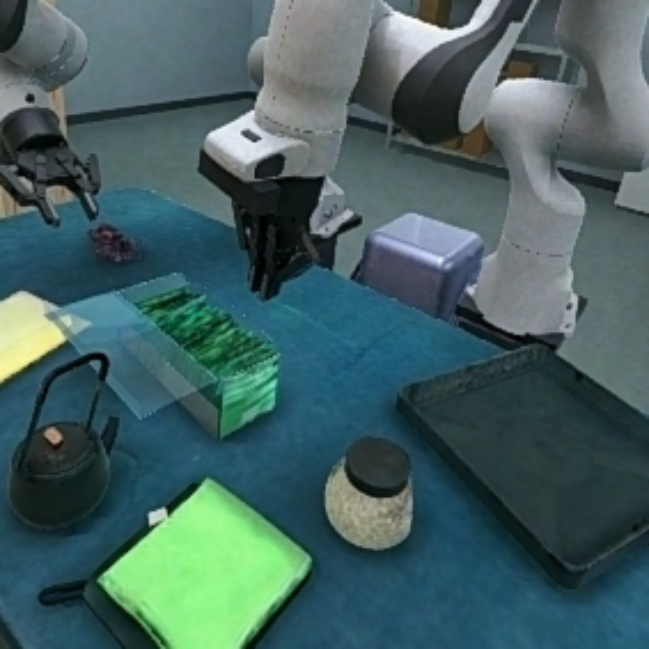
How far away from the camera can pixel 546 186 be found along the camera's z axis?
2.699 feet

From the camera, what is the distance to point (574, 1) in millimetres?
688

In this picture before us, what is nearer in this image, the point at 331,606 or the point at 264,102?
the point at 264,102

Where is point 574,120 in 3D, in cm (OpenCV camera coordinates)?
(34.9, -28.9, 75.2)

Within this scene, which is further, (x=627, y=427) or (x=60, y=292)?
(x=60, y=292)

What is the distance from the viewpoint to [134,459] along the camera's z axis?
65.6 centimetres

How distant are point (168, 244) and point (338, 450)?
0.599 m

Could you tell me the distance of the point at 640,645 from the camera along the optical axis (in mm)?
557

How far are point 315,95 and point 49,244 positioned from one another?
2.584ft

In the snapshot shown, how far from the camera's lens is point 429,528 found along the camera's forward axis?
629mm

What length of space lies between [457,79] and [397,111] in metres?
0.061

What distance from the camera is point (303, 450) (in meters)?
0.695

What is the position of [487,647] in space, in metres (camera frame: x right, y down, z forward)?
(0.138, 0.268, 0.538)

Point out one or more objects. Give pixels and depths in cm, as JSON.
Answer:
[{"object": "dark kettle", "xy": [88, 489], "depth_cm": 57.1}, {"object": "black rectangular tray", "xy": [526, 434], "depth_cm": 75.7}, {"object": "clear box", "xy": [97, 324], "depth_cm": 69.9}, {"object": "glass jar", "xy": [386, 514], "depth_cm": 56.8}]

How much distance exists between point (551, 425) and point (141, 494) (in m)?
0.517

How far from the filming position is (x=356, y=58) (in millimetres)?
448

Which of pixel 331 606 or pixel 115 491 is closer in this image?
pixel 331 606

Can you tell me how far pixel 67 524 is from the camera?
0.576 meters
